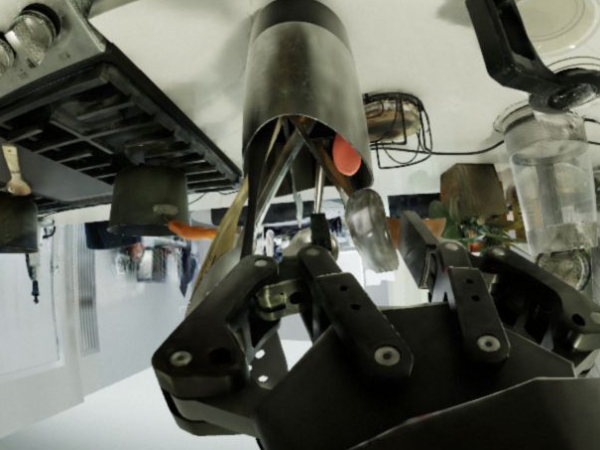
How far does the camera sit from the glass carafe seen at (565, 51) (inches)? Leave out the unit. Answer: 8
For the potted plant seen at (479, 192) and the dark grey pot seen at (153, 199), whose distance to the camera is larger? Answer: potted plant
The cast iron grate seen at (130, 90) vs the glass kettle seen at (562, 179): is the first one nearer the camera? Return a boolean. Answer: True
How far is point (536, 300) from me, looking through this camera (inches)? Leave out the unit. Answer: 4
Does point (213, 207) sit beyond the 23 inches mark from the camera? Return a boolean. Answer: True
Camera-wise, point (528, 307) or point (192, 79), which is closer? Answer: point (528, 307)
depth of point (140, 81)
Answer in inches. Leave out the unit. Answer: 15
